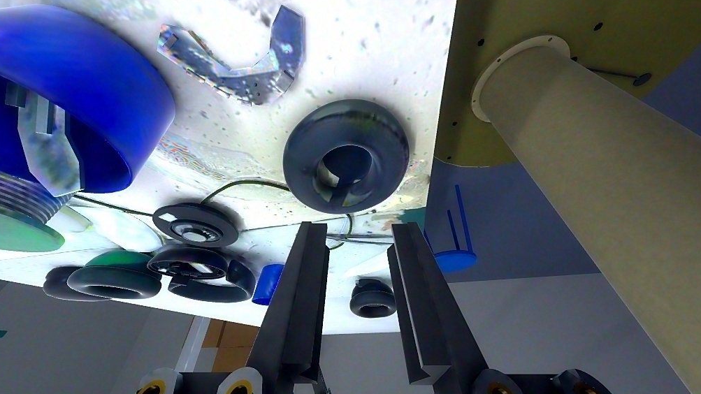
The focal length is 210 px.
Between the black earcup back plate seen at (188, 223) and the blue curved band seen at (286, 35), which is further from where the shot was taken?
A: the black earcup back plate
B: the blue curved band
A

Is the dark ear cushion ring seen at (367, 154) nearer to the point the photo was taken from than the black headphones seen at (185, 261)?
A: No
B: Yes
B

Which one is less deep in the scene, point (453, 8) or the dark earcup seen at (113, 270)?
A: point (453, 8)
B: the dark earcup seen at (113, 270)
A

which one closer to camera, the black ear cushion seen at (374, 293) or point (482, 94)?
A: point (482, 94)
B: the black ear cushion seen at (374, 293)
B

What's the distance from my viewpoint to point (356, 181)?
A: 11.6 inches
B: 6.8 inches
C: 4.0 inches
B

